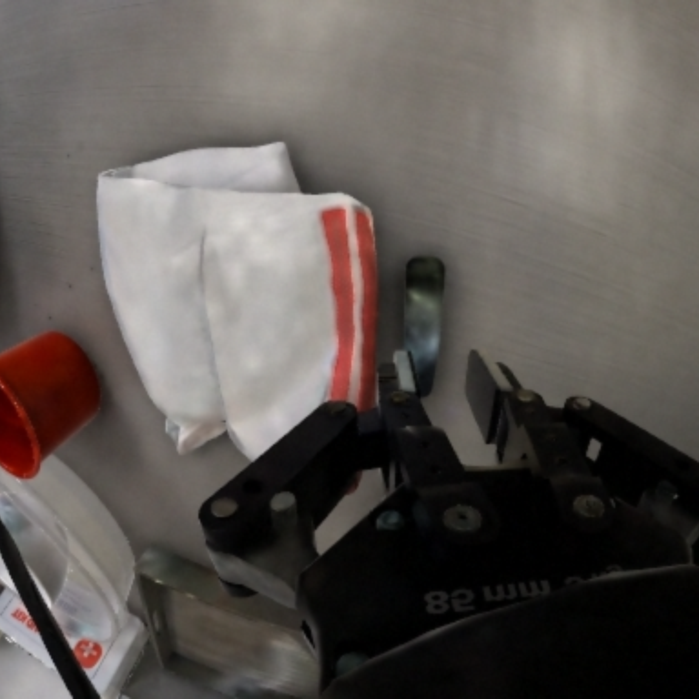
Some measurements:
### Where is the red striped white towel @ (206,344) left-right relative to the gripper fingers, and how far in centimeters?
Estimate: 11.8 centimeters to the left.

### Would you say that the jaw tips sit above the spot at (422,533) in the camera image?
Yes.

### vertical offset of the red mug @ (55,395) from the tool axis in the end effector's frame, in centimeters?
Go 4.9 centimeters down.

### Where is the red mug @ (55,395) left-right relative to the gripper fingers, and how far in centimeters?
Estimate: 23.1 centimeters to the left.

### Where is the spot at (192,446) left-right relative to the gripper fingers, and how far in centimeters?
Estimate: 14.2 centimeters to the left.

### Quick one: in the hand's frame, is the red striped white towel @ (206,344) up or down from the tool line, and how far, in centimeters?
It's 1.5 centimeters down in the gripper's frame.

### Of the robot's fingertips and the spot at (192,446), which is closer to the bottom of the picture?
The spot at (192,446) is closer to the bottom edge than the robot's fingertips.

